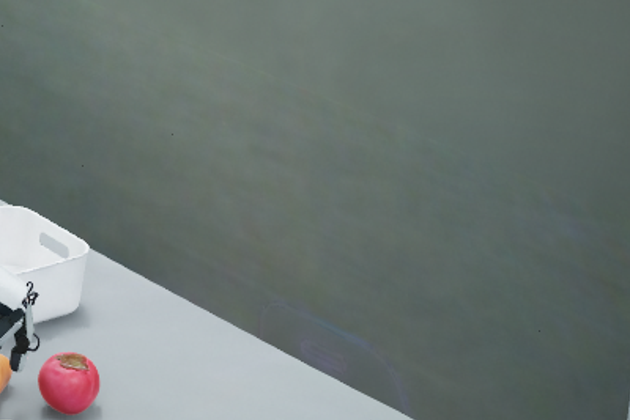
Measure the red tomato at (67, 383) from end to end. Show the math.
Physical size ≈ 8.2 cm
Edge pixels: (47, 404), (91, 360)
Size in the image = √((91 - 47)² + (404 - 360)²) = 62 px
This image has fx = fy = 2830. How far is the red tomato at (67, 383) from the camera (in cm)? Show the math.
Distance from the camera = focal length · physical size / size in the image = 2830 · 8.2 / 62 = 374.3 cm
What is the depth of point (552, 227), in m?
3.670
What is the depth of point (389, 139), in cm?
387.2
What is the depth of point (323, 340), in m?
4.071
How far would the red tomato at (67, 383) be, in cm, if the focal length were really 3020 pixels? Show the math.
Distance from the camera = focal length · physical size / size in the image = 3020 · 8.2 / 62 = 399.4 cm
